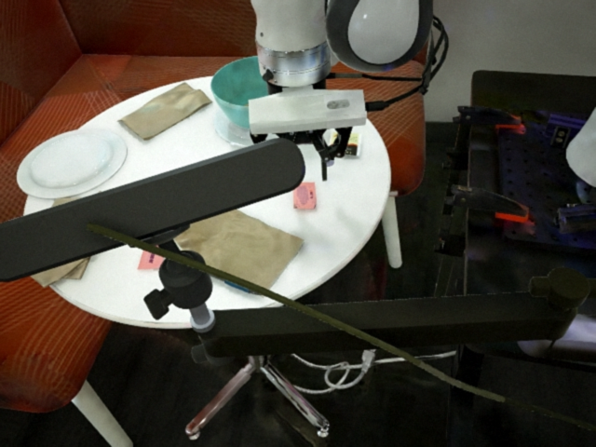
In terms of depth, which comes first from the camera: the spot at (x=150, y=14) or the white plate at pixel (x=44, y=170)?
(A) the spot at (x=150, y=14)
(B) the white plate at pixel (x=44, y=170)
(B) the white plate at pixel (x=44, y=170)
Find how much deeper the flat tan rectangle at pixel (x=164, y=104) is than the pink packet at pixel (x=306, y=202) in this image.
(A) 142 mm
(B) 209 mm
(B) 209 mm
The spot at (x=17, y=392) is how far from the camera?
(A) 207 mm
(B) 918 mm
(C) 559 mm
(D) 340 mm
(B) 918 mm
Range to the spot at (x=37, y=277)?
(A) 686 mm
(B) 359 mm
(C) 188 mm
(A) 686 mm
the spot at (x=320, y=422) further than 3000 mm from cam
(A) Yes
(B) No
(B) No
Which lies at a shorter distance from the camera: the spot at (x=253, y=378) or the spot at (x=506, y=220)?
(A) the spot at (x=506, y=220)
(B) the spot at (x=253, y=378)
(A) the spot at (x=506, y=220)
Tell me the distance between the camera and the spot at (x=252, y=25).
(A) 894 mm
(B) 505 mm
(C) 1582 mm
(C) 1582 mm
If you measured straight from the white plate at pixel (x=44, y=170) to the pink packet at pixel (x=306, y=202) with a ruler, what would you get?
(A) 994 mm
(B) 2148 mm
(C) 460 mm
(C) 460 mm
